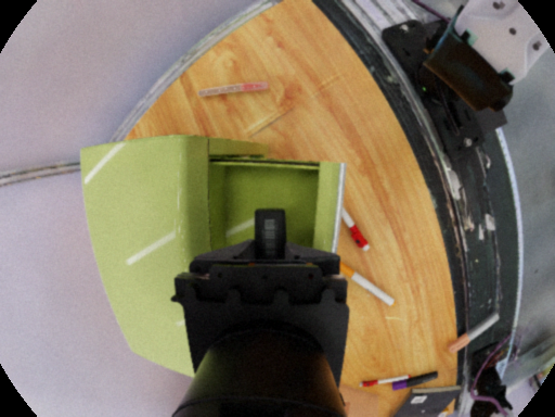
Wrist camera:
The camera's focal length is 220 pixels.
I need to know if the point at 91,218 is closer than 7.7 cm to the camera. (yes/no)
No
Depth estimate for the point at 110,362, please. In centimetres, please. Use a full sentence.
The camera is separated from the point at 110,362 by 33.2 cm.
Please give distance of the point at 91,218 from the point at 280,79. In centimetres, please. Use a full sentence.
The point at 280,79 lies at a distance from the point at 91,218 of about 29.4 cm.
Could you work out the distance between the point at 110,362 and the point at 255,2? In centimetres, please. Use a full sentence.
The point at 110,362 and the point at 255,2 are 86.0 cm apart.
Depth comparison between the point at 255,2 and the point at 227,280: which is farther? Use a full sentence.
Seen from the camera, of the point at 255,2 and the point at 227,280 the further one is the point at 255,2.
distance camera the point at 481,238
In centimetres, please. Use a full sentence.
Seen from the camera, the point at 481,238 lies at a depth of 22.7 cm.
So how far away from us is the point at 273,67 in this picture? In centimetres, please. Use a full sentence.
In this image, the depth of the point at 273,67 is roughly 27.3 cm.
